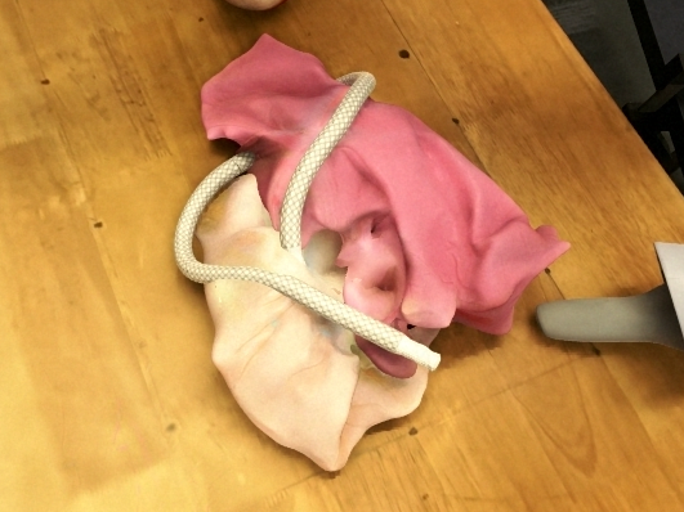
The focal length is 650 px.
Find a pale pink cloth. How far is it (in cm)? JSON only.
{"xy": [275, 373], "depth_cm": 39.6}
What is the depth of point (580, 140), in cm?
54.4
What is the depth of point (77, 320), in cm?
45.6
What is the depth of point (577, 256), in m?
0.50
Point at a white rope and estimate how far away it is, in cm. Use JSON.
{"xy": [204, 275], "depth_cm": 43.4}
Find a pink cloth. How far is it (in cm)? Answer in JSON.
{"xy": [390, 174], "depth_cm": 39.1}
